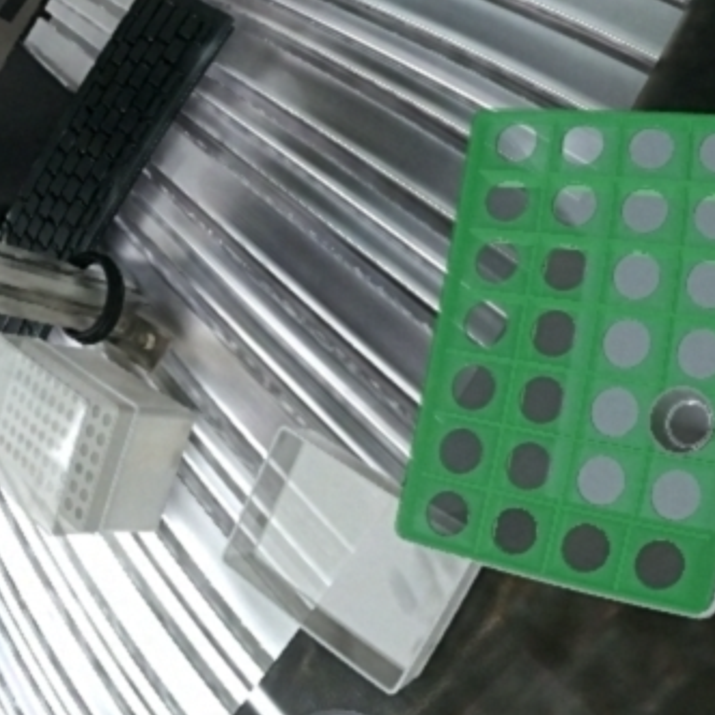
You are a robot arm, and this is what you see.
depth of the point at column 509, row 65
A) 33.4 centimetres
B) 16.3 centimetres
A) 33.4 centimetres
Which is nearest the camera out of the pipette tip holder at column 601, row 261 and the translucent lid at column 403, row 601?
A) the pipette tip holder
B) the translucent lid
A) the pipette tip holder
What distance separates the point at column 220, row 584 from the camera?
A) 8.0 centimetres
B) 17.6 centimetres
C) 84.8 centimetres
D) 38.6 centimetres
D) 38.6 centimetres
distance camera the white pipette tip box at column 91, row 472
A) 24.5 centimetres
B) 35.5 centimetres
C) 51.4 centimetres
D) 74.4 centimetres
B) 35.5 centimetres
